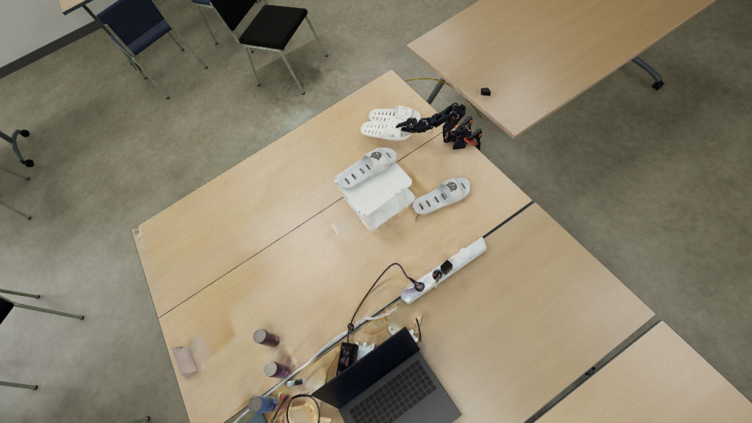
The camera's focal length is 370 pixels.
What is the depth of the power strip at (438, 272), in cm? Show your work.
Actual size ≈ 39.1 cm
Edges: (401, 296), (485, 244)
Size in the image = √((485 − 401)² + (296 − 244)²) = 99 px
Depth = focal length × actual size / size in the image = 370 × 39.1 / 99 = 146.1 cm
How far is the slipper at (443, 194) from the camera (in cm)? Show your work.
Actual size ≈ 27.6 cm
Edges: (414, 210), (469, 182)
Size in the image = √((469 − 414)² + (210 − 182)²) = 62 px
Depth = focal length × actual size / size in the image = 370 × 27.6 / 62 = 164.7 cm
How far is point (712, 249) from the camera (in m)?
2.015
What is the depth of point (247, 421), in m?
1.364
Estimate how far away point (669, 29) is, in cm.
184.7
